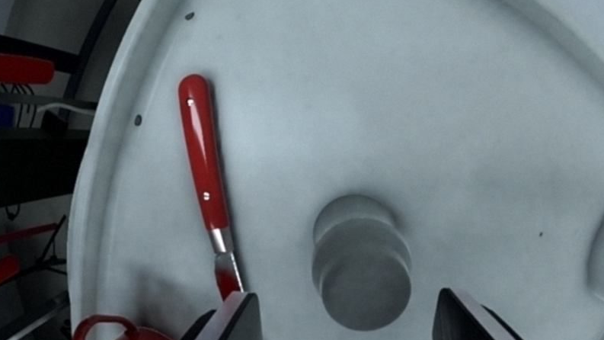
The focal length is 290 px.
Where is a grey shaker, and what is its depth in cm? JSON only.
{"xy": [361, 266], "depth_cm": 8.1}
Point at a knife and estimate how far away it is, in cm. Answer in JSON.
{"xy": [200, 119], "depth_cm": 13.5}
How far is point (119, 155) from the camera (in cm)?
14.5
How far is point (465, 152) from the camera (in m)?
0.15
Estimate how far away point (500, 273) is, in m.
0.15
